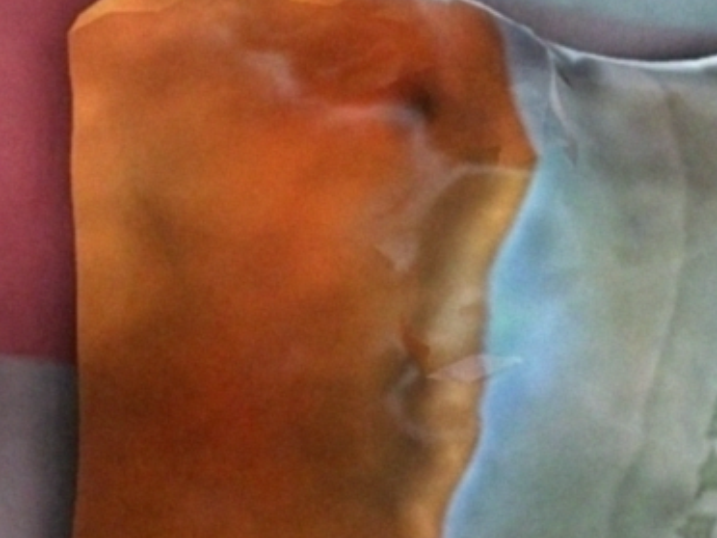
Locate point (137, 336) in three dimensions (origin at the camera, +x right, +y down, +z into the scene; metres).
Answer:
(-0.021, 0.006, 0.203)

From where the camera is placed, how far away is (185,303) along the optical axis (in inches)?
7.91

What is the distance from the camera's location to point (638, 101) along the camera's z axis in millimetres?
204

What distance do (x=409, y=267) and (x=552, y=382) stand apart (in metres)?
0.018

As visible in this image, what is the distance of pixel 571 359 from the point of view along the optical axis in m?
0.201

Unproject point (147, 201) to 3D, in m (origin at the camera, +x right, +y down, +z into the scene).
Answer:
(-0.020, -0.006, 0.200)

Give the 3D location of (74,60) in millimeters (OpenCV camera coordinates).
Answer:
(-26, -19, 200)

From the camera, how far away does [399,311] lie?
0.198 meters

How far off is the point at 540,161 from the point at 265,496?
0.041m

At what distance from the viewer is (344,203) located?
0.645ft

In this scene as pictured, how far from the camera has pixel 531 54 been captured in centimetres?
20.1

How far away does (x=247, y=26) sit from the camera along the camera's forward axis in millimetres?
194

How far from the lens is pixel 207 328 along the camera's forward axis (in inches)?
7.92

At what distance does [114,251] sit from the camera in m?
0.202
